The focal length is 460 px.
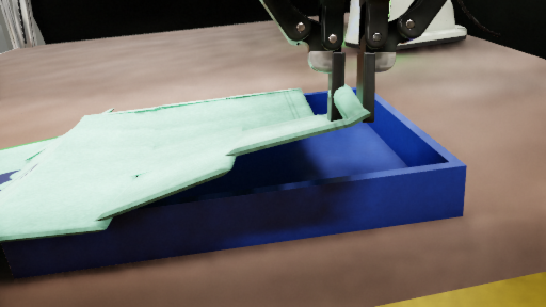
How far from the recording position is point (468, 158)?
0.405 metres

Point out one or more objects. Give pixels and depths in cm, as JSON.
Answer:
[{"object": "shirt", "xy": [98, 160], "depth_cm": 36.8}]

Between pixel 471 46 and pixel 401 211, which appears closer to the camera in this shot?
pixel 401 211

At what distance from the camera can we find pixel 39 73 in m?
1.012

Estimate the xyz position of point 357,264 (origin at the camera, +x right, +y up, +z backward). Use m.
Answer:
(0.052, -0.068, -0.280)

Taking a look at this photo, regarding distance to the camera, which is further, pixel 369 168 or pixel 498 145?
pixel 498 145

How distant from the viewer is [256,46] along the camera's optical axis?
1071 mm

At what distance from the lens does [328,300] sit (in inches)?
9.99

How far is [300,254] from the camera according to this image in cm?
29.6

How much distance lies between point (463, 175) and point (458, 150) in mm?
125

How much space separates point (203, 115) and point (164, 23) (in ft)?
3.813

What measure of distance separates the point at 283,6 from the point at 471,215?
0.194 metres

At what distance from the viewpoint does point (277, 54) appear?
0.946 m

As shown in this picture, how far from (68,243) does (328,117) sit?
18.3 cm

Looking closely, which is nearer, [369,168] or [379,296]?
[379,296]

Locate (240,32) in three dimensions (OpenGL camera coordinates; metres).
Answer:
(-0.094, 0.349, -1.325)

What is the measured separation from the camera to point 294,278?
27.3 cm

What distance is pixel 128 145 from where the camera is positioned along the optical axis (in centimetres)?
39.8
